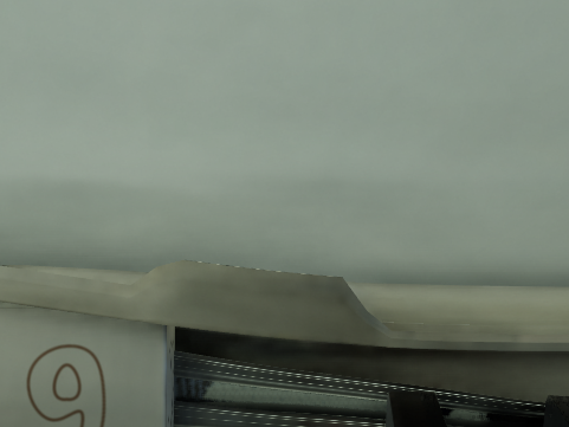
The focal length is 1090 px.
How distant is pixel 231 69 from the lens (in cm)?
17.3

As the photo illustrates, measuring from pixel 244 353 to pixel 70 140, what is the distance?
0.156ft

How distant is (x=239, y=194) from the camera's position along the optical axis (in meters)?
0.18

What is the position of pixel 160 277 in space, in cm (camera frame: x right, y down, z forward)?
(-1.7, 0.9, 15.2)

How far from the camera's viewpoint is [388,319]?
0.17m

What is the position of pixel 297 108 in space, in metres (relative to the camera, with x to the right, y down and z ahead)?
(0.002, -0.017, 0.175)

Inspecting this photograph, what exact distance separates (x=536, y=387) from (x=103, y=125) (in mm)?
88

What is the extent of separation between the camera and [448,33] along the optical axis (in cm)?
17.1

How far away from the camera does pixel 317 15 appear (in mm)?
170

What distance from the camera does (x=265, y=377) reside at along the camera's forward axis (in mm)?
184

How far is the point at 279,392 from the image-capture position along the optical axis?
0.603 feet

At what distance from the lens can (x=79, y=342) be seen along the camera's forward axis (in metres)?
0.16

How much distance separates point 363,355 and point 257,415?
0.02 metres

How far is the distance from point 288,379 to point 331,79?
5.0cm

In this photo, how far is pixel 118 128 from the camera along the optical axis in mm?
176

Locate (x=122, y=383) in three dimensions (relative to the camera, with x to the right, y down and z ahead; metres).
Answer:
(-0.024, 0.025, 0.158)

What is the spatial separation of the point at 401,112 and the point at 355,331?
40mm
